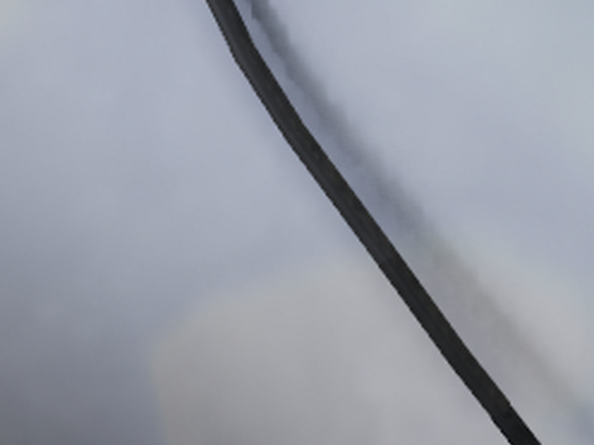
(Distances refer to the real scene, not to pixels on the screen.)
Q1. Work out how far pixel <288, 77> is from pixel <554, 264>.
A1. 8.7cm

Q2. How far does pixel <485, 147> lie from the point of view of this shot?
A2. 28.0cm

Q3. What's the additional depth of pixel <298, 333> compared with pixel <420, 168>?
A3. 5.2cm

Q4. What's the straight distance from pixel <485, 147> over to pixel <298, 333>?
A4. 9.7cm

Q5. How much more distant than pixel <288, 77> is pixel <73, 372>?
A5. 11.7cm

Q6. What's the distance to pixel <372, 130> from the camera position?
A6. 29.3cm

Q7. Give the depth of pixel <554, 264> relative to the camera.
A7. 28.7cm

